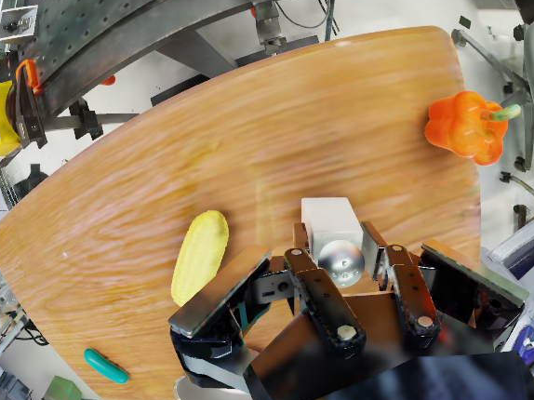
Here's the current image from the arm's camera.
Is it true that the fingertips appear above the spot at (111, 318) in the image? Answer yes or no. Yes.
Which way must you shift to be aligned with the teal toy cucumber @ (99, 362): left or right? Left.
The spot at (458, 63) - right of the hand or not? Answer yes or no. Yes
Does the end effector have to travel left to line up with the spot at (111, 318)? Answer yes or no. Yes
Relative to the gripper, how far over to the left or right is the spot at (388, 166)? 4.8 cm to the right or so.
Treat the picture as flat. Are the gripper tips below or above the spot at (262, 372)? In the picture, the gripper tips are above the spot at (262, 372).
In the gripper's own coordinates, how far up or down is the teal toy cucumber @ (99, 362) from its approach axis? Go 19.6 cm down.
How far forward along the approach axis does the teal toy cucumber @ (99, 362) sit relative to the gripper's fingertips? Approx. 2.0 cm.
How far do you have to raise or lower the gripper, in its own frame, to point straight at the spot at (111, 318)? Move 12.2 cm down.
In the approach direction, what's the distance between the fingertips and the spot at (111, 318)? Estimated 3.6 cm.
